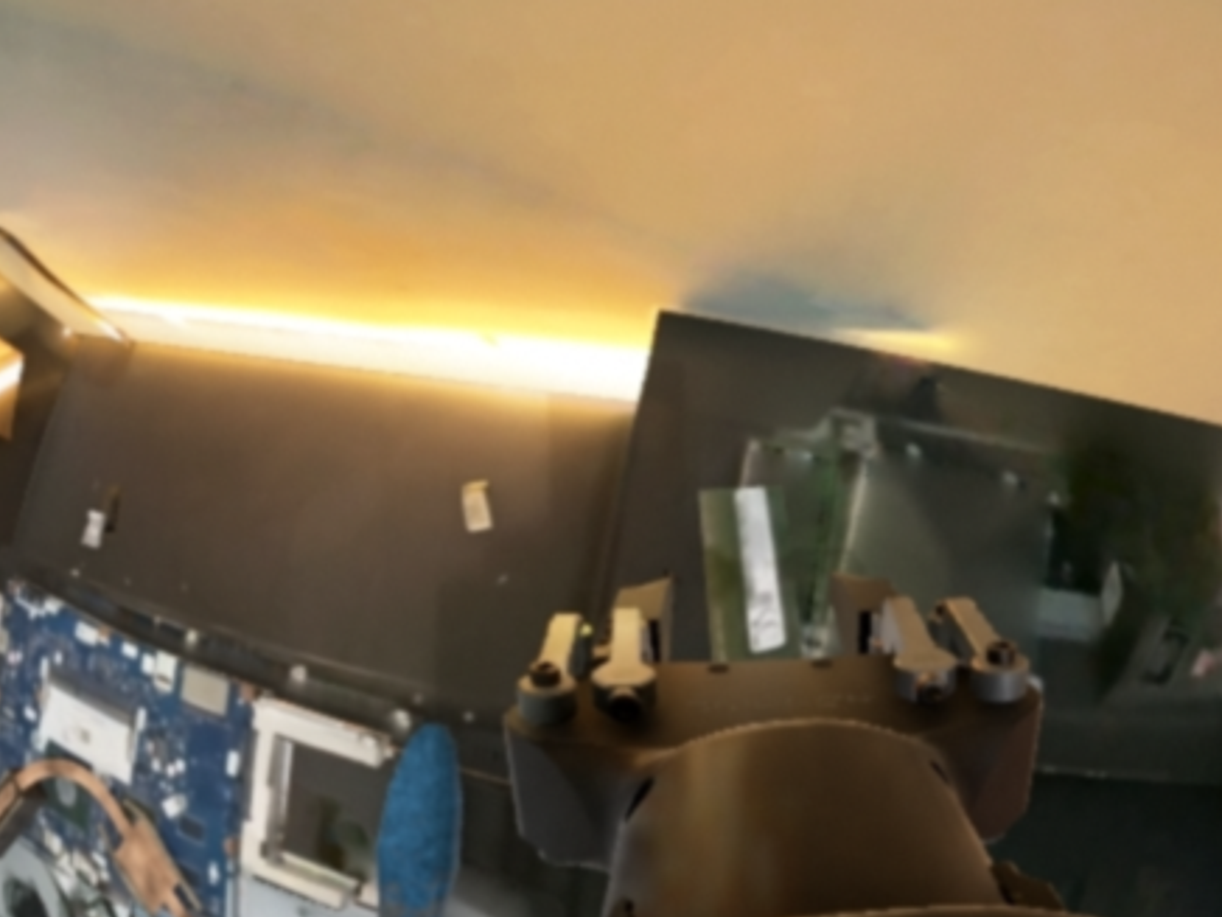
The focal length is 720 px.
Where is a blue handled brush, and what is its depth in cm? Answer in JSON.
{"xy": [404, 851], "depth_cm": 20.5}
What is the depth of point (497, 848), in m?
0.22
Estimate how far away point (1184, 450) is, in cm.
23.2
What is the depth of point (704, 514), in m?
0.23
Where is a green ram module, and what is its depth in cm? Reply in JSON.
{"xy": [755, 635], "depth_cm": 21.7}
